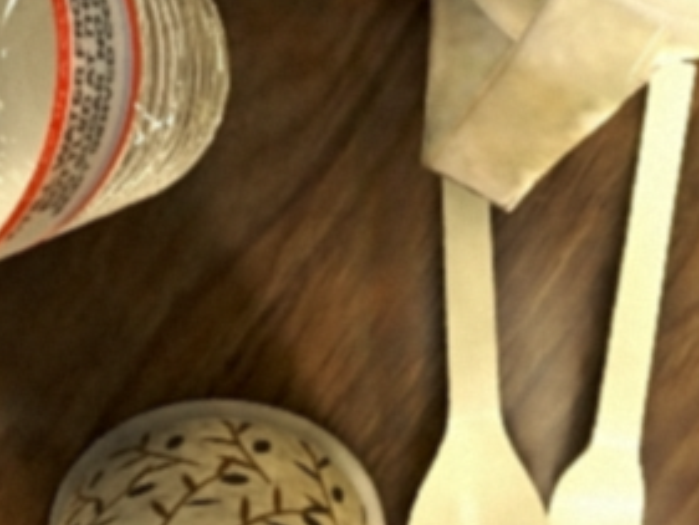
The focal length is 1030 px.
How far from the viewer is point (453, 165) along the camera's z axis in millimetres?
213

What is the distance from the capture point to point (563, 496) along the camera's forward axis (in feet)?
0.864

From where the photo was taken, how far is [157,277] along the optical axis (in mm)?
260

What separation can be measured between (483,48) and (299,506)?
0.112 meters

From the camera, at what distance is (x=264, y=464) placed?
24.3cm

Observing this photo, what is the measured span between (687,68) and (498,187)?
0.066 metres

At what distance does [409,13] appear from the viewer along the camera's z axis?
249mm

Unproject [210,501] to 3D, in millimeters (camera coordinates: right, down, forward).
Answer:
(-31, 53, 224)

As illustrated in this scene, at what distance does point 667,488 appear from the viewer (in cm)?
26.4

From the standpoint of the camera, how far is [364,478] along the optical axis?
0.263 metres

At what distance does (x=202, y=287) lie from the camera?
0.854 feet

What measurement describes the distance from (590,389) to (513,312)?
0.029m

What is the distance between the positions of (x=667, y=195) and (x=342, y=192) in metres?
0.078

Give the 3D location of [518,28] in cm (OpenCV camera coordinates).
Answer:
(3.6, -4.9, 22.3)
